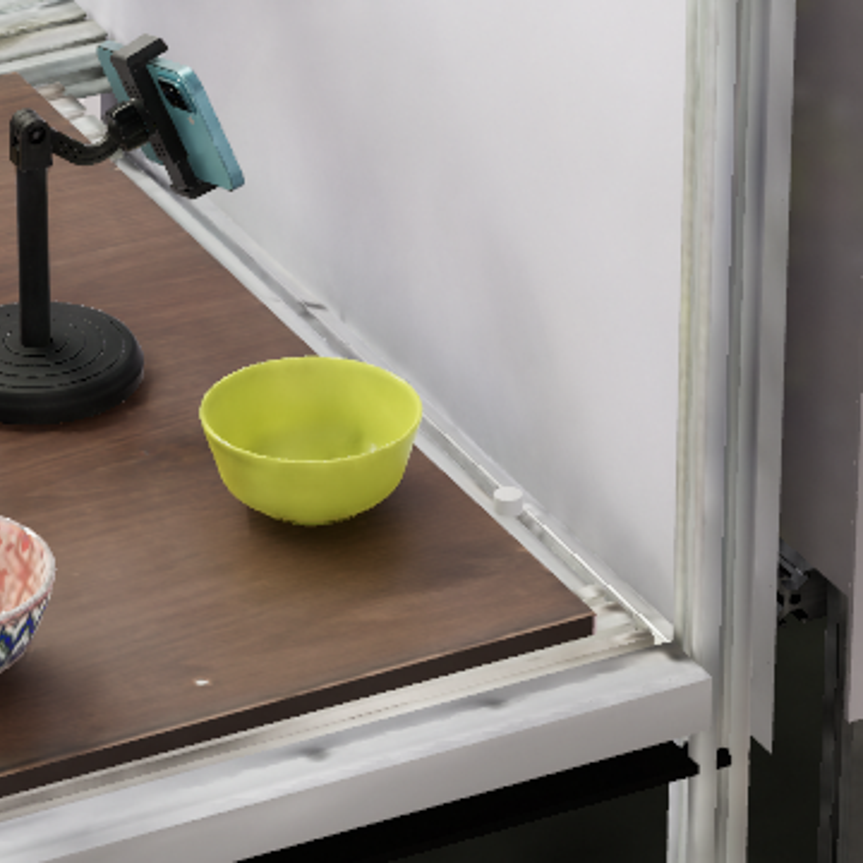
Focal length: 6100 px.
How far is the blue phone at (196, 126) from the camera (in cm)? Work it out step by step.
Physical size ≈ 7.4 cm
Edge pixels: (167, 60), (225, 188)
Size in pixels = √((225 − 167)² + (188 − 60)²) = 141 px
Depth = focal length × physical size ÷ size in pixels = 6100 × 7.4 ÷ 141 = 320.1 cm
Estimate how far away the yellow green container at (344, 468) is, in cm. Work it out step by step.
Physical size ≈ 10.4 cm
Edge pixels: (209, 441), (414, 441)
Size in pixels = 414 − 209 = 205 px
Depth = focal length × physical size ÷ size in pixels = 6100 × 10.4 ÷ 205 = 309.5 cm
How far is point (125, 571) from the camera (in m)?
3.08
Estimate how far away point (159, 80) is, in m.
3.18
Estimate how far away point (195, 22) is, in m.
3.51
